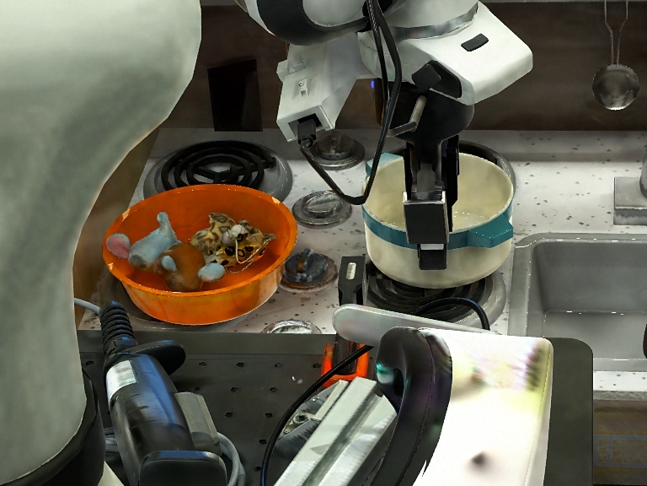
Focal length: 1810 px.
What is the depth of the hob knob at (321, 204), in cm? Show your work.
Real size ~ 3.7 cm
Endpoints: (301, 204), (343, 204)
Apparent size = 343 - 301 = 42 px
Depth = focal length * real size / apparent size = 1810 * 3.7 / 42 = 159.5 cm
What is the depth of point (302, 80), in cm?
129.6
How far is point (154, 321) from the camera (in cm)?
147.5
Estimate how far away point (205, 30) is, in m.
1.678
